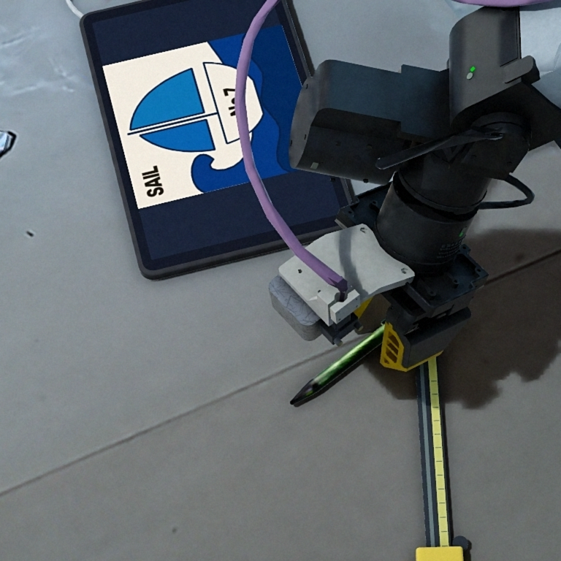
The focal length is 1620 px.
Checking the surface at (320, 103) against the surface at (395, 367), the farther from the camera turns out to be the surface at (395, 367).
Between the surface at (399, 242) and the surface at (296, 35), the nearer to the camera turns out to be the surface at (399, 242).
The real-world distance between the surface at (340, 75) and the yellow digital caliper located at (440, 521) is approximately 306 mm.
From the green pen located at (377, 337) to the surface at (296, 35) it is 274 mm.
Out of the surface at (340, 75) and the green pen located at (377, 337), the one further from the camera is the green pen located at (377, 337).
